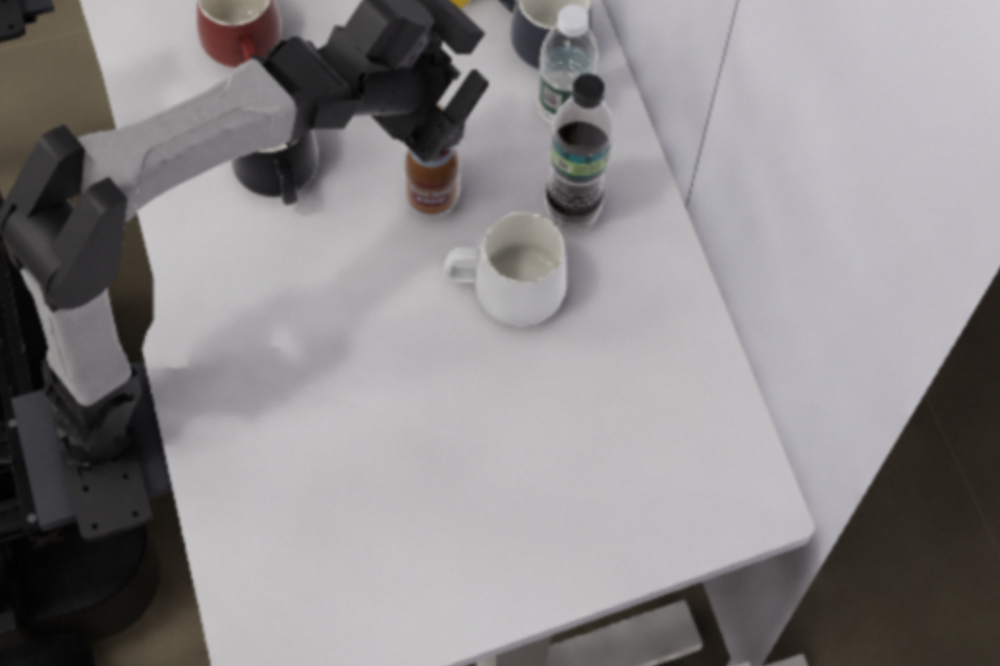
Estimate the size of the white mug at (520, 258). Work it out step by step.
Physical size ≈ 11.3 cm
Endpoints: (482, 305), (551, 222)
Apparent size = √((551 − 482)² + (305 − 222)²) = 108 px
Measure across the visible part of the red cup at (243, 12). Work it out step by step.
Physical size ≈ 9.1 cm
Endpoints: (197, 28), (275, 2)
Apparent size = √((275 − 197)² + (28 − 2)²) = 82 px
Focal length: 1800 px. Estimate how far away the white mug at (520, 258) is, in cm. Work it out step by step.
Depth = focal length × physical size ÷ apparent size = 1800 × 11.3 ÷ 108 = 188.3 cm
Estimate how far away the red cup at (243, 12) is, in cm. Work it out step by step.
Depth = focal length × physical size ÷ apparent size = 1800 × 9.1 ÷ 82 = 199.8 cm
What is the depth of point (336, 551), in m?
1.735
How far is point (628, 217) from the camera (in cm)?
193.2
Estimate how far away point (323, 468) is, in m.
1.777
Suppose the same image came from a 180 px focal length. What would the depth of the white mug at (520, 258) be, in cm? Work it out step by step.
Depth = focal length × physical size ÷ apparent size = 180 × 11.3 ÷ 108 = 18.8 cm
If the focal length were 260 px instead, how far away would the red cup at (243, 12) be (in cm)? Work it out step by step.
Depth = focal length × physical size ÷ apparent size = 260 × 9.1 ÷ 82 = 28.9 cm
